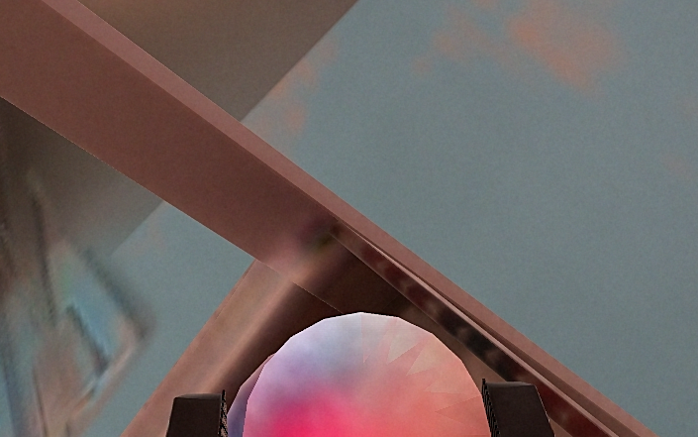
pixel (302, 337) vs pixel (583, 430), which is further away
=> pixel (583, 430)
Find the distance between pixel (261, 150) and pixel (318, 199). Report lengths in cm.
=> 2.4
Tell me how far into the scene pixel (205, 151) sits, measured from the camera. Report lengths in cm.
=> 27.3
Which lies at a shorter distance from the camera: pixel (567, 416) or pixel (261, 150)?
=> pixel (567, 416)
